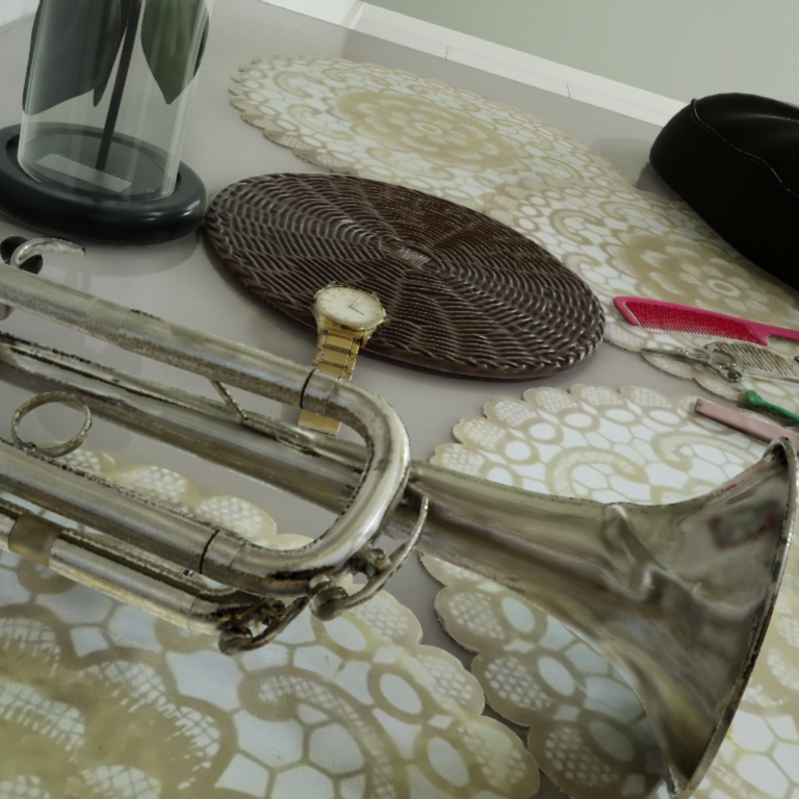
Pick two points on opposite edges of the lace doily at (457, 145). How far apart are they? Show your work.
True span ~ 32.8 cm
Edges: (229, 84), (606, 185)
Apparent span = sqrt((606 - 229)**2 + (185 - 84)**2) = 390 px
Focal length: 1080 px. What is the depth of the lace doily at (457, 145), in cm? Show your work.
Depth = focal length * true span / apparent span = 1080 * 32.8 / 390 = 90.8 cm
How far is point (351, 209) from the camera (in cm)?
70.1
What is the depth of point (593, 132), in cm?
107.3
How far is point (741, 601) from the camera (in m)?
0.299
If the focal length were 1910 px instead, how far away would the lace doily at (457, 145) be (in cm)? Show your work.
Depth = focal length * true span / apparent span = 1910 * 32.8 / 390 = 160.6 cm
